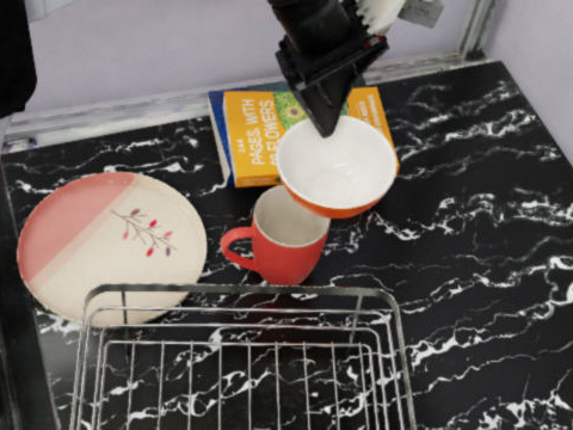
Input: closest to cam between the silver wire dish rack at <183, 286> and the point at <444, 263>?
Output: the silver wire dish rack at <183, 286>
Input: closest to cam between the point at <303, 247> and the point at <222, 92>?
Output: the point at <303, 247>
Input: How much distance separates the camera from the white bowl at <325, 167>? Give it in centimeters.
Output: roughly 89.8 cm
